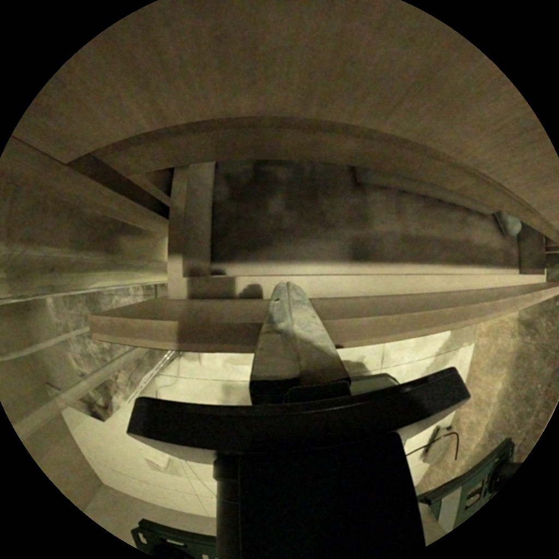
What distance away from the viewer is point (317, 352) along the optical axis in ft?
0.234

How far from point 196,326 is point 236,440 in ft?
0.275

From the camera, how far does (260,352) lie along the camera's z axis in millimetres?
72

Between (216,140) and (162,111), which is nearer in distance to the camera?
(162,111)

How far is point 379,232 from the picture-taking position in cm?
34.1

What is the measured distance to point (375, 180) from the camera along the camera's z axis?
31.6 cm

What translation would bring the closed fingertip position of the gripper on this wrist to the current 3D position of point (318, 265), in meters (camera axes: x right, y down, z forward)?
(0.059, -0.027, 0.210)

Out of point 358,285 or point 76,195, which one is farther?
point 358,285

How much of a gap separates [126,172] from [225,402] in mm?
690

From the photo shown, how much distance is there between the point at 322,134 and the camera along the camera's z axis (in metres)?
0.113

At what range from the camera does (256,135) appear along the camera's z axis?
11.5cm

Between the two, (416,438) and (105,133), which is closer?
(105,133)

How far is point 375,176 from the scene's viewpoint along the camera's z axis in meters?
0.299

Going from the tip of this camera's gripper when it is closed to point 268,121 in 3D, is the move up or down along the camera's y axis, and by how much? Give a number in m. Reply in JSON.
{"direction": "up", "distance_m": 0.099}

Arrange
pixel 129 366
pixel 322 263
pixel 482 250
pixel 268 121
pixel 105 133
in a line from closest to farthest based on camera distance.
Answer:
pixel 105 133 < pixel 268 121 < pixel 322 263 < pixel 482 250 < pixel 129 366

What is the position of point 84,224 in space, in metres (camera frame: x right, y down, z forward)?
(-0.211, -0.060, 0.152)

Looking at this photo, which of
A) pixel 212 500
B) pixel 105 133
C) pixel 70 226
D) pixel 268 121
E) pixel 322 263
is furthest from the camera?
pixel 212 500

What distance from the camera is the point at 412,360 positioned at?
64.3 centimetres

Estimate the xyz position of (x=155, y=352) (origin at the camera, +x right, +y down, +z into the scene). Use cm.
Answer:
(-38.2, 22.5, 54.5)

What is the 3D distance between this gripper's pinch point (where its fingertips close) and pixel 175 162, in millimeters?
133

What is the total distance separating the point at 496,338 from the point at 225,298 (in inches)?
42.75

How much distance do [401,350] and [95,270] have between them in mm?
844

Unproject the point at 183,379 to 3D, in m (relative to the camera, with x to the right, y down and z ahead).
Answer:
(-0.317, 0.330, 0.592)

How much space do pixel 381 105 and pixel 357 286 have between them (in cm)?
18.4

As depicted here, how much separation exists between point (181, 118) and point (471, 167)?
215mm

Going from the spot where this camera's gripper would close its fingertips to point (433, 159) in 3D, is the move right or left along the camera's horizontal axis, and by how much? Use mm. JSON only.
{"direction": "right", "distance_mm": 119}

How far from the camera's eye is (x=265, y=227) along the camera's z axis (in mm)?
328
